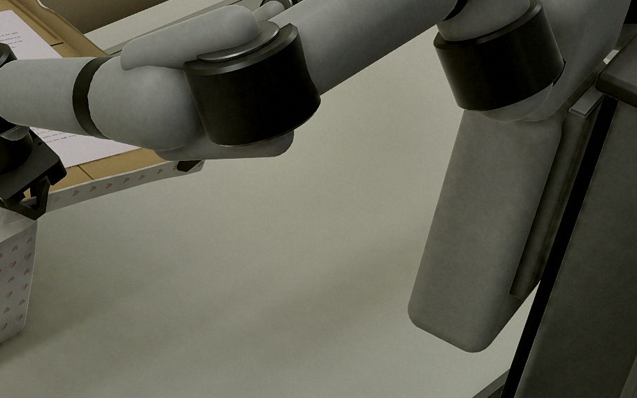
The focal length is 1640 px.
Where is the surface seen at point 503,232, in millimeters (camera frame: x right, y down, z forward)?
(174, 32, 1544)

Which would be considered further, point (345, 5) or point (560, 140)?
point (560, 140)

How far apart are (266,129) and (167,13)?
4.038 feet

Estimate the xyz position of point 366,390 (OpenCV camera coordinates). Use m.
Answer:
(0.052, 0.210, 1.801)

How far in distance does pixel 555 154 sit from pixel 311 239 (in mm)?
551

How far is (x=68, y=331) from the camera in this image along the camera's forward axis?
1788mm

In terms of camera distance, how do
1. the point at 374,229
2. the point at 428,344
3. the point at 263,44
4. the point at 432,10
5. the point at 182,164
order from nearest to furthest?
the point at 263,44 < the point at 432,10 < the point at 182,164 < the point at 428,344 < the point at 374,229

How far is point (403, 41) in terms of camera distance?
1256 millimetres

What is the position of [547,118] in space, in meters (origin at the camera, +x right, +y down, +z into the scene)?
(0.206, -0.072, 1.482)

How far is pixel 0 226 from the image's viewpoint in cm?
167.1

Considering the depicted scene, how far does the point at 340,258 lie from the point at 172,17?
0.56 metres

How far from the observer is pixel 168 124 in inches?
46.82

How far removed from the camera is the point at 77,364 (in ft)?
5.74

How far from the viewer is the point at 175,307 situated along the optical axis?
6.078 feet

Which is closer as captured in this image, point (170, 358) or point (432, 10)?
point (432, 10)

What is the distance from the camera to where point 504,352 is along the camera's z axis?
1897 mm

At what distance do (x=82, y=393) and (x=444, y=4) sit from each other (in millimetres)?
663

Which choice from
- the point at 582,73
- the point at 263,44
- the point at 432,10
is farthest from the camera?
the point at 582,73

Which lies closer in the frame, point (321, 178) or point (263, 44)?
point (263, 44)

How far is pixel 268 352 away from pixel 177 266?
168mm

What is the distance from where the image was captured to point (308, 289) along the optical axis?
1922 mm

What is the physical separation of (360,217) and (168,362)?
0.38 m

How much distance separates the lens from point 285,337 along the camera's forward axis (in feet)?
6.06
